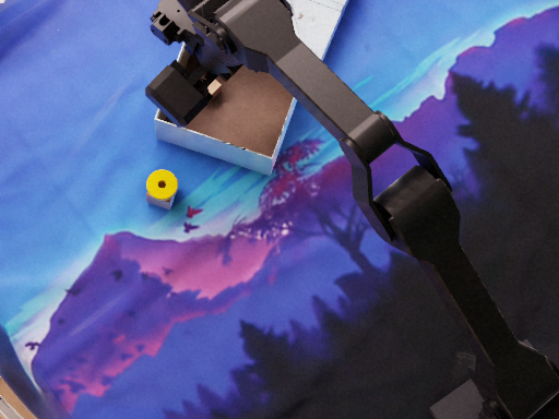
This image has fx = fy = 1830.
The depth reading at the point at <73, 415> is 209 cm.
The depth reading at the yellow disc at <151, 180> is 213 cm.
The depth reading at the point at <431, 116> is 221 cm.
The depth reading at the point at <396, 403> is 211 cm.
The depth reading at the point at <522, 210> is 218 cm.
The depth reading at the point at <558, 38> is 224 cm.
